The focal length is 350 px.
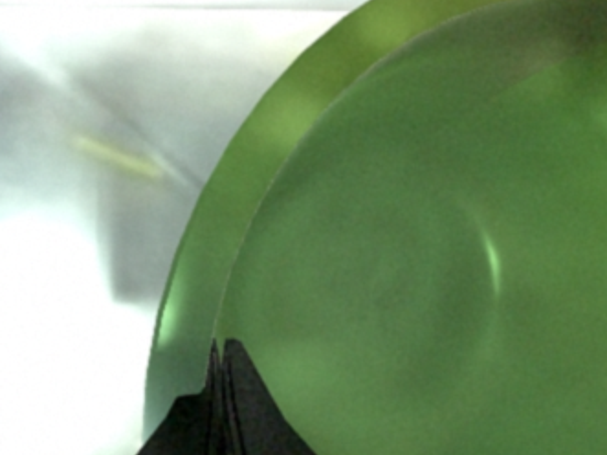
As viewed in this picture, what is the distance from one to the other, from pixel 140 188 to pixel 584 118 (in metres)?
0.180

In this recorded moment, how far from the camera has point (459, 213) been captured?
0.652 feet

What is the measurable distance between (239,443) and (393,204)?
0.143m

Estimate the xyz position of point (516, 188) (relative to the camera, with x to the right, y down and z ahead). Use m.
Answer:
(0.083, -0.019, 0.189)

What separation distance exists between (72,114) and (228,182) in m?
0.141

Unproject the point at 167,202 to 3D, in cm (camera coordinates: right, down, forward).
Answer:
(-7.7, -1.4, 17.8)

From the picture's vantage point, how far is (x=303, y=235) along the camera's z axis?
0.533 feet

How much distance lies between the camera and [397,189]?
18.3cm

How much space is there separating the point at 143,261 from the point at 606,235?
0.655 feet

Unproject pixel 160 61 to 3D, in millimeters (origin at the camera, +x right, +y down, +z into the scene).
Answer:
(-76, -87, 163)

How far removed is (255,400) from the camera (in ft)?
0.218

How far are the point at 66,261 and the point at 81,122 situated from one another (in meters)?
0.073

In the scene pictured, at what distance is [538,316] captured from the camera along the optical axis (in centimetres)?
20.5

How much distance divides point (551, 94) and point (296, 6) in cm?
12.0

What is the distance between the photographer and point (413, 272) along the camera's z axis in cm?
19.0

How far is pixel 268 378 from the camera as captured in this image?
0.159 metres

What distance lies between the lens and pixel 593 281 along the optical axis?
0.193 meters

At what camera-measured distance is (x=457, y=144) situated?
0.576 ft
